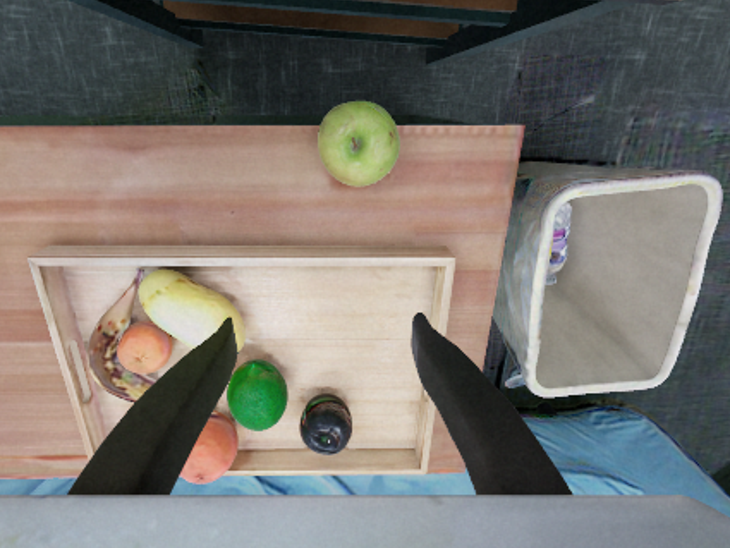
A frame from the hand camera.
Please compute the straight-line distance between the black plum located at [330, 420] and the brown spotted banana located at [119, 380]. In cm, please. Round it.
24 cm

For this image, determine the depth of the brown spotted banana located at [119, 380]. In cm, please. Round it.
42 cm

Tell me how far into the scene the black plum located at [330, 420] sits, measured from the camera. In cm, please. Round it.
44 cm

